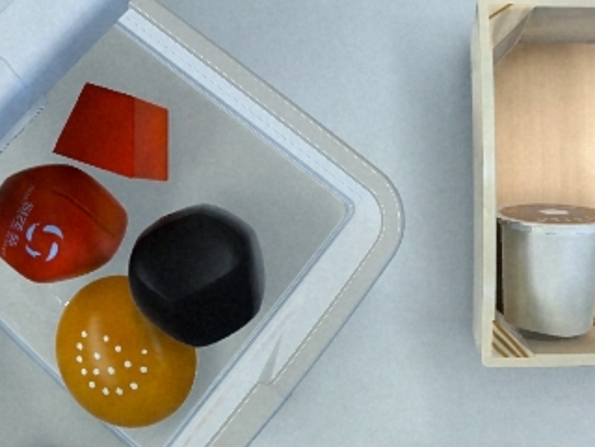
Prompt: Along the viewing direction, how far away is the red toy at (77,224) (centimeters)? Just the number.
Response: 29.3

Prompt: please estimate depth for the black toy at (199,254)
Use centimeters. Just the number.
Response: 27.2

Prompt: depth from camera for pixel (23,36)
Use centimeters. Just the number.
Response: 20.1

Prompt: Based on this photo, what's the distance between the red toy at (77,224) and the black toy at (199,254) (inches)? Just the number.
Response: 2.4

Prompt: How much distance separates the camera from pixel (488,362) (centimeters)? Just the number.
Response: 24.2

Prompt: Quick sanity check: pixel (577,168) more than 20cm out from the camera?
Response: yes

